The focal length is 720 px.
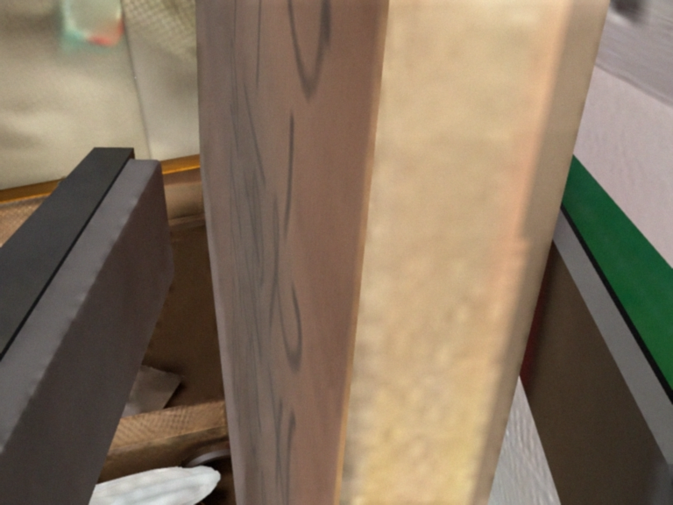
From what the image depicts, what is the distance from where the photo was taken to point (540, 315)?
6.1cm

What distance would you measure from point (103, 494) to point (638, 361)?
254 millimetres

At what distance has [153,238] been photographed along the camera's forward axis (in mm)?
71

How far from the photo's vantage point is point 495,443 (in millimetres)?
67

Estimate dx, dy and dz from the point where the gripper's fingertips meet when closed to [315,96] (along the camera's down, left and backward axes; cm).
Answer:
(-1.2, 0.2, 0.8)

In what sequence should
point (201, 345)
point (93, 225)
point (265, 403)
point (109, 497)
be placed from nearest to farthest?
point (93, 225)
point (265, 403)
point (109, 497)
point (201, 345)

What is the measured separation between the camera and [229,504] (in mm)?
297

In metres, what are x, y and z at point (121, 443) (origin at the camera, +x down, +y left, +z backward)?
(0.072, 0.082, -0.274)

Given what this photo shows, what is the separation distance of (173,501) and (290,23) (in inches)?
8.67

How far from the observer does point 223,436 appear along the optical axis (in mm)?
279

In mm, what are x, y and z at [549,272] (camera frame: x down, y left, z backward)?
(2, -17, -59)

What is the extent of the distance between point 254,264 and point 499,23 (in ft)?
0.301

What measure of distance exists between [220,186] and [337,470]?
0.173 metres

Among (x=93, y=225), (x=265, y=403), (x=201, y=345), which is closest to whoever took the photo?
(x=93, y=225)

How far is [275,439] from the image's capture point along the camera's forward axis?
11.2cm

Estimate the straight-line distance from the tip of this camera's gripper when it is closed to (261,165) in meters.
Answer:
0.042

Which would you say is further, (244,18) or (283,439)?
(244,18)

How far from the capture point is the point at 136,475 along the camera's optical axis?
26.8 cm

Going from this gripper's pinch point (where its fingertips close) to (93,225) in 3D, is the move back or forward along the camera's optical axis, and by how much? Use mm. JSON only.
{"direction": "back", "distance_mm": 17}

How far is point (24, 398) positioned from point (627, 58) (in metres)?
0.199

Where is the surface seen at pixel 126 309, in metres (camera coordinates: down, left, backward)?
(0.005, 0.018, -0.062)

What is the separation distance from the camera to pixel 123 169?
0.071 meters

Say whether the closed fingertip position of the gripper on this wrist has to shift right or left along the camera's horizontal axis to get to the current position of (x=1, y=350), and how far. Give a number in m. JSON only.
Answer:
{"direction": "left", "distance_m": 0.021}

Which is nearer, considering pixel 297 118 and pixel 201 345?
pixel 297 118

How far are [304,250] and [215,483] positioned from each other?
0.696ft

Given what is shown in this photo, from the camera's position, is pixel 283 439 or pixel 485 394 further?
pixel 283 439

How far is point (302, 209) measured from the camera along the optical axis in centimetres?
7.9
